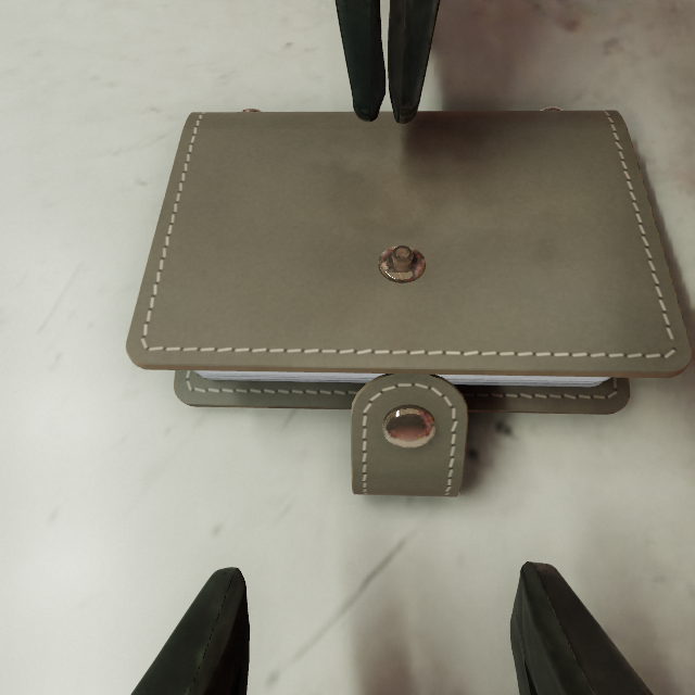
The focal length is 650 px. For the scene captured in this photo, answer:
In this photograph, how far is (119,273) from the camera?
164 mm

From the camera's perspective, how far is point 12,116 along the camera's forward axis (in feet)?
0.590

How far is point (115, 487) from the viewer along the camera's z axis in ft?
0.488

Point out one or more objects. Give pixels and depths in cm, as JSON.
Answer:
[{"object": "grey card holder", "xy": [438, 219], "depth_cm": 13.5}]

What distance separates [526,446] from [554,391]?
0.046ft

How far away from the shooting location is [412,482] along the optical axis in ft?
0.432

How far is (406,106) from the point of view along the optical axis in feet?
0.386

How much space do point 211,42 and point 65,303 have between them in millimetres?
85

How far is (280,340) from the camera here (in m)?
0.121

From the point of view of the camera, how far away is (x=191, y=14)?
0.614 ft

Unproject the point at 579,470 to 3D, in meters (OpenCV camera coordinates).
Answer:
(0.052, 0.028, 0.145)

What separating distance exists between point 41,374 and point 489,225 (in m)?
0.111

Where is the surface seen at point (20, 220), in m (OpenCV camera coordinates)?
(-0.086, -0.033, 0.170)

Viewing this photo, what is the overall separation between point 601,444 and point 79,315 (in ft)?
0.421

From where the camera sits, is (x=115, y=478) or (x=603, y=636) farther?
(x=115, y=478)

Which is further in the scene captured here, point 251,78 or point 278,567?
point 251,78

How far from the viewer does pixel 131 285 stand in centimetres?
16.3

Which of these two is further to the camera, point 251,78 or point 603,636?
point 251,78
